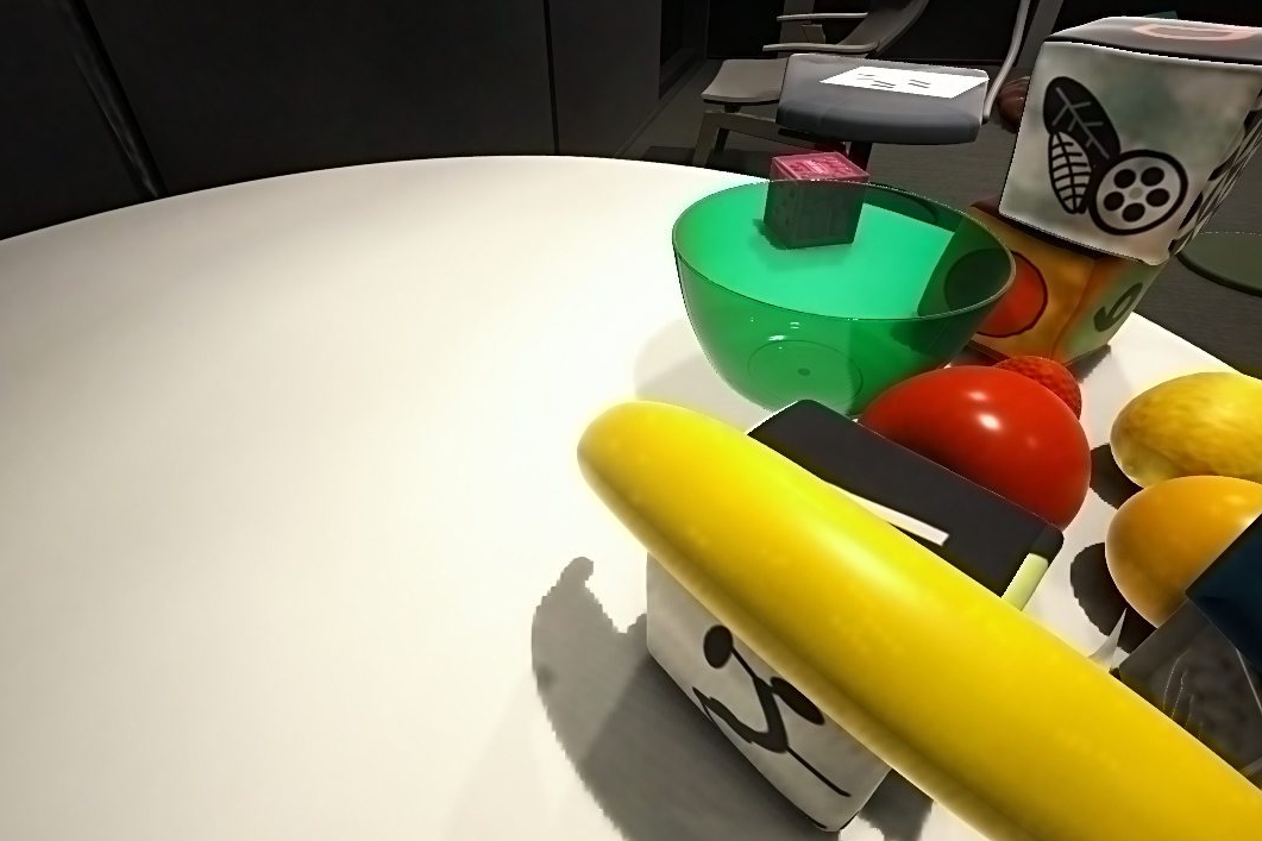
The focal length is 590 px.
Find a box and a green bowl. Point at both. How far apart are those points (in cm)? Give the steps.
Box: at (1128, 181), depth ≈ 25.2 cm
Green bowl: at (766, 259), depth ≈ 35.8 cm
Gap across the image ≈ 12.4 cm
Depth gap = 35.8 - 25.2 = 10.6 cm
Total distance = √(gap across the image² + depth gap²) = √(12.4² + 10.6²) = 16.3 cm
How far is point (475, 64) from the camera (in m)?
1.550
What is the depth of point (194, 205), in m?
0.582
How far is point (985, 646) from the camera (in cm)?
9.6
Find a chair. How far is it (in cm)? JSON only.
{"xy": [885, 110], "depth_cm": 131.7}
